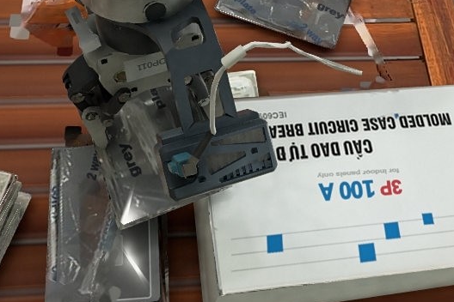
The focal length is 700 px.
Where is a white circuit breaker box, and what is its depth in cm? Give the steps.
Location: (432, 160)
Endpoints: (365, 90), (396, 293)
Size in pixels = √((396 - 365)² + (293 - 90)²) = 205 px
Real size ≈ 16.8 cm
Depth = focal length · real size / size in pixels = 700 · 16.8 / 205 = 57.4 cm
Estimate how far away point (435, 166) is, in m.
0.575
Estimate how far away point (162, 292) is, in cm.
53.9
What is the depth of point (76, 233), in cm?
54.0
